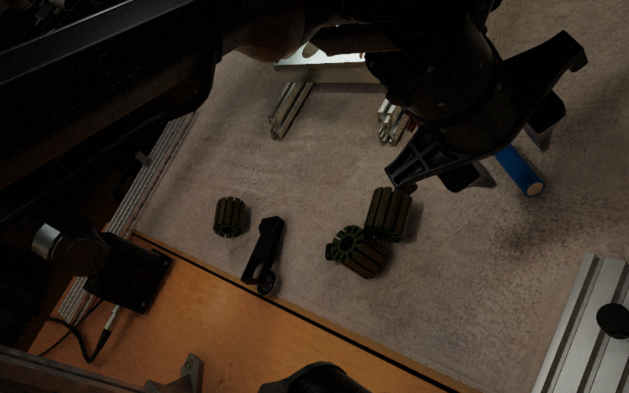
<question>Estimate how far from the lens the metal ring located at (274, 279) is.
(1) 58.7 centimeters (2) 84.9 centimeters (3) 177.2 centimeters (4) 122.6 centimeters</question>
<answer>1</answer>
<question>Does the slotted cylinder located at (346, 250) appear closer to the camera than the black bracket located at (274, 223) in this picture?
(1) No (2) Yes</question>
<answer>2</answer>
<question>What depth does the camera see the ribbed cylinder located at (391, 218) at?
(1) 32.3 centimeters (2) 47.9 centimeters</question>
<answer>2</answer>
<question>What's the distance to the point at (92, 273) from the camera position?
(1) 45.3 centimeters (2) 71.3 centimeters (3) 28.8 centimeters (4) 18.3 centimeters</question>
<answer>2</answer>
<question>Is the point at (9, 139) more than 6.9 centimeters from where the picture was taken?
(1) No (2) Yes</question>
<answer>2</answer>
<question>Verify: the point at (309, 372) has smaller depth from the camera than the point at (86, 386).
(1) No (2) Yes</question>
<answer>2</answer>
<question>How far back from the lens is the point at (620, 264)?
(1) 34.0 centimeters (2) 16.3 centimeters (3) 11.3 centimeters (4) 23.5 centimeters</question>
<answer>1</answer>
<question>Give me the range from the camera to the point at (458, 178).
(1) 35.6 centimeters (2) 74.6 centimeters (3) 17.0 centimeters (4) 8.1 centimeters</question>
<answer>1</answer>
